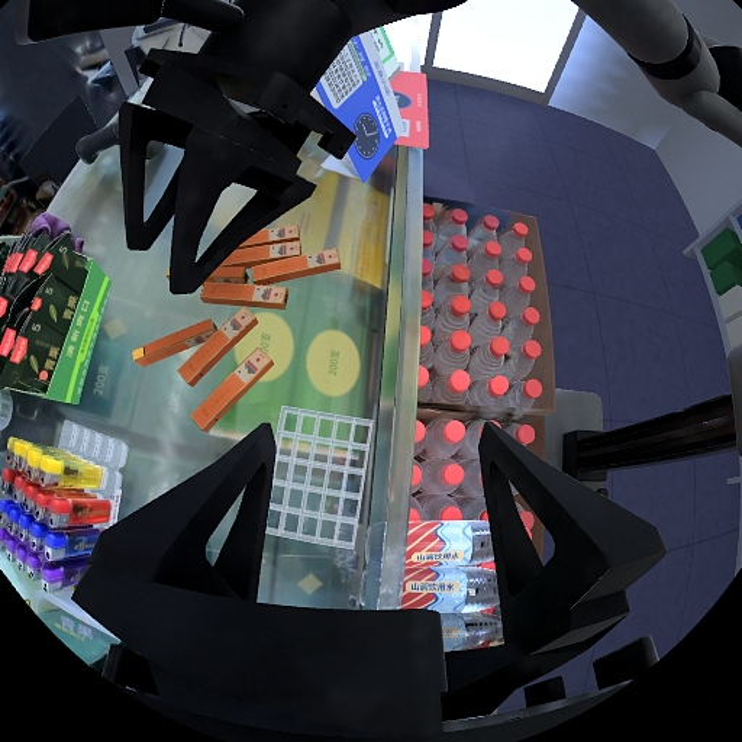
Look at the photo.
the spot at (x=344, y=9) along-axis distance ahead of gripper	7.8 cm
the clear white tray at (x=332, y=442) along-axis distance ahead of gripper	9.5 cm
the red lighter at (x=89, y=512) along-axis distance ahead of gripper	1.2 cm
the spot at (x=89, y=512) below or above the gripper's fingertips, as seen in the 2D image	below
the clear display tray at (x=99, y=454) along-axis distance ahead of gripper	7.0 cm
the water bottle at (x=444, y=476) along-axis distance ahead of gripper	22.4 cm
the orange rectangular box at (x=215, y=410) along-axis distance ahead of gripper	10.6 cm
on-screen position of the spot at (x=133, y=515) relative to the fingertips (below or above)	below
